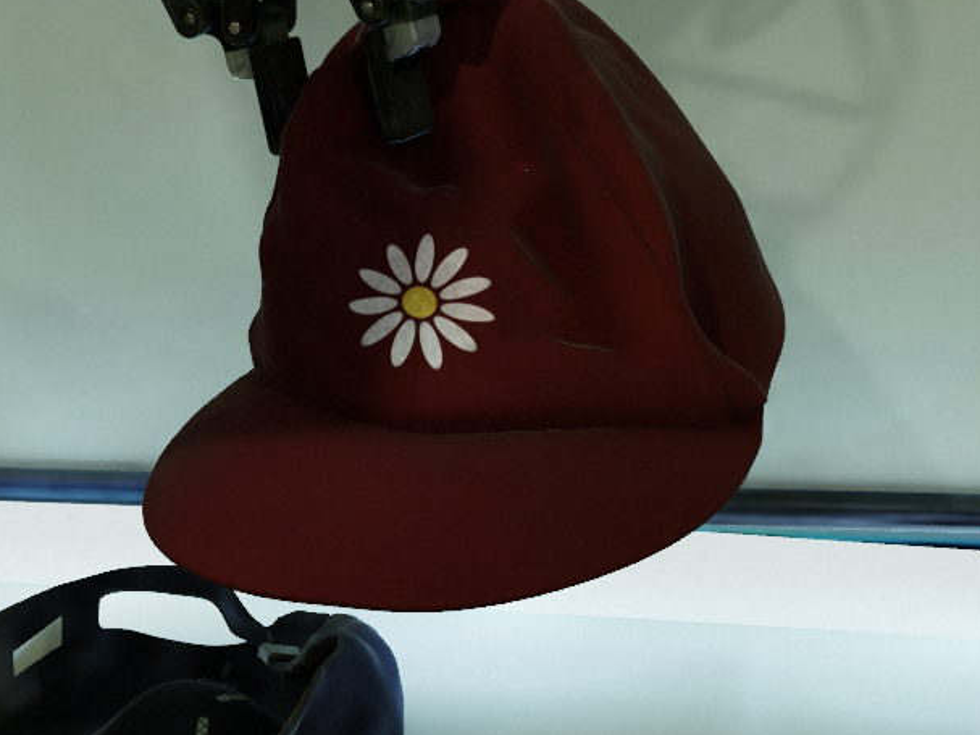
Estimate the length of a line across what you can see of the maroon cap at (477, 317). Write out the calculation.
Real span ≈ 17.3 cm
Edges: (261, 234), (763, 427)
Span in pixels = √((763 − 261)² + (427 − 234)²) = 538 px
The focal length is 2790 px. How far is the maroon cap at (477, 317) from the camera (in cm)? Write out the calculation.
Depth = focal length × real span / span in pixels = 2790 × 17.3 / 538 = 89.7 cm
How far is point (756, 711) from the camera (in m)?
1.12
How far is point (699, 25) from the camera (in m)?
1.17
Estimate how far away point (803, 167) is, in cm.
116.7
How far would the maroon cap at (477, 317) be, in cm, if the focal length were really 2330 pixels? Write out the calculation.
Depth = focal length × real span / span in pixels = 2330 × 17.3 / 538 = 74.9 cm
